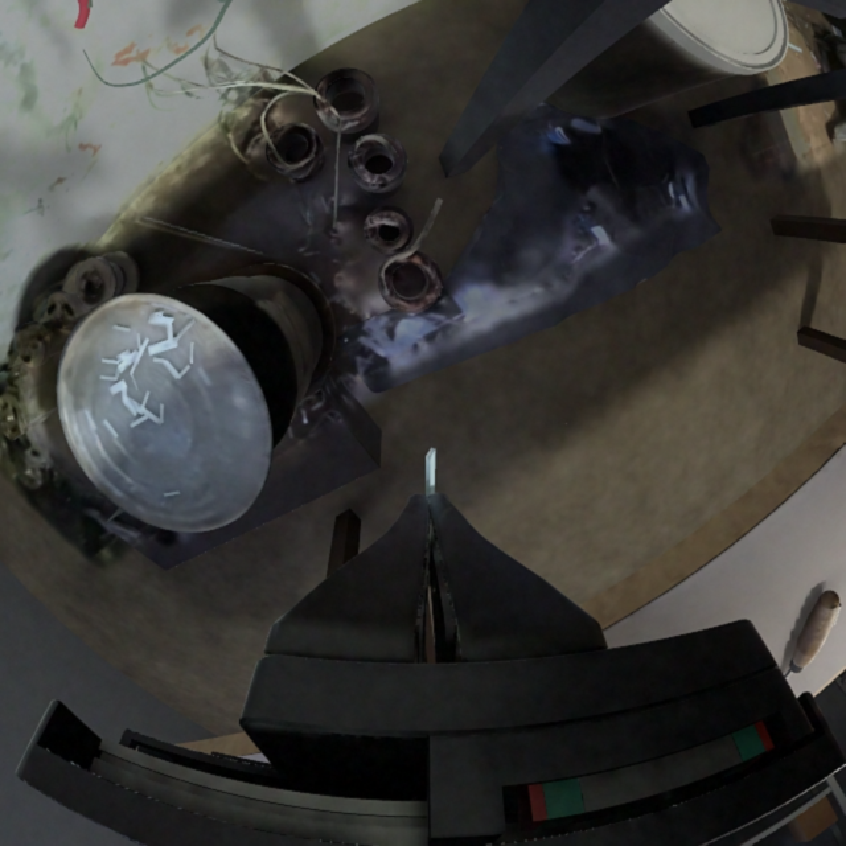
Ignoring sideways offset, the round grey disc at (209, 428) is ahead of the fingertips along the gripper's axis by 284mm.
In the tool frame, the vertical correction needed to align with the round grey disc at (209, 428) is 114mm down.
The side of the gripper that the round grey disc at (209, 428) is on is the left.
